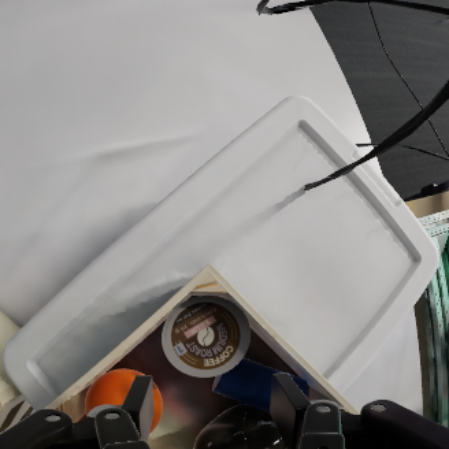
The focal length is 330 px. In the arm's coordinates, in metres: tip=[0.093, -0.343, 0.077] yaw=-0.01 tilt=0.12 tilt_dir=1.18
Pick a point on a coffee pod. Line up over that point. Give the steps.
Coffee pod: pixel (201, 331)
Where the gripper would land: (204, 374)
Offset right in the picture ≈ -0.001 m
Offset up in the picture ≈ 0.024 m
Picture right, in the arm's axes = (cos(yaw), sin(yaw)) = (cos(-0.01), sin(-0.01)) = (1.000, -0.010)
Picture up, in the arm's axes = (-sin(yaw), cos(yaw)) = (0.010, 1.000)
Move = offset right * picture right + offset up * picture up = -0.001 * (1.000, -0.010) + 0.024 * (0.010, 1.000) = (-0.001, 0.024) m
Goal = tip + move = (0.093, -0.343) + (-0.001, 0.024) = (0.092, -0.319) m
Length of the move = sqrt((-0.001)^2 + 0.024^2) = 0.024 m
Lined up before moving (within 0.02 m)? 0.024 >= 0.02, so no
